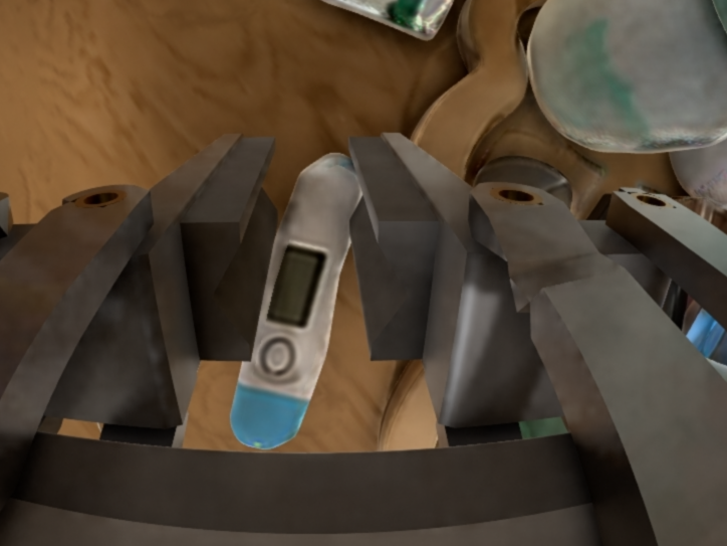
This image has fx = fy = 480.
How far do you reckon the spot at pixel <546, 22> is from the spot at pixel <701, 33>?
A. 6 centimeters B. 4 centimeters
A

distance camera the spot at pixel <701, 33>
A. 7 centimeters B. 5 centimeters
A

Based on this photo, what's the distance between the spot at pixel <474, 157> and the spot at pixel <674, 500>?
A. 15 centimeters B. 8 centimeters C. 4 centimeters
A

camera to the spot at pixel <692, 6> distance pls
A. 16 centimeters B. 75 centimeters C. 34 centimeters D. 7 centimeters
D

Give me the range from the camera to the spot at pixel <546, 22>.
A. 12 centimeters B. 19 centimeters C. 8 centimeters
A

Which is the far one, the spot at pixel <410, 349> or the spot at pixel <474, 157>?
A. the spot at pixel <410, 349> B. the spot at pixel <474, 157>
B

